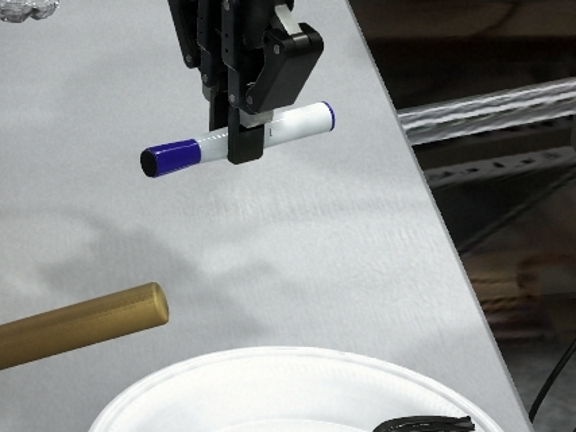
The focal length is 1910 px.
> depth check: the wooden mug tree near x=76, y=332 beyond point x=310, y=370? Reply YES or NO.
NO
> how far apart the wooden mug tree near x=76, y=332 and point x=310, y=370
56.3 cm
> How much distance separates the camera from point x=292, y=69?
105.8 cm
